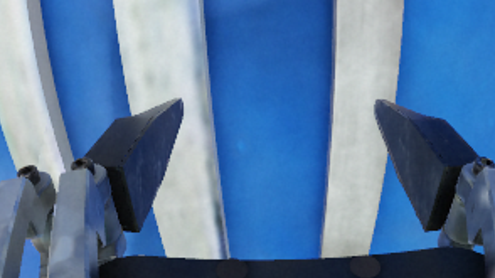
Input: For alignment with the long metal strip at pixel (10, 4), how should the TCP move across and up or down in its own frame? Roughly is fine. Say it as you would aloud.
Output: Six inches left and two inches up.
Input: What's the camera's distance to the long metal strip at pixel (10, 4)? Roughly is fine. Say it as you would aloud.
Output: Seven inches.
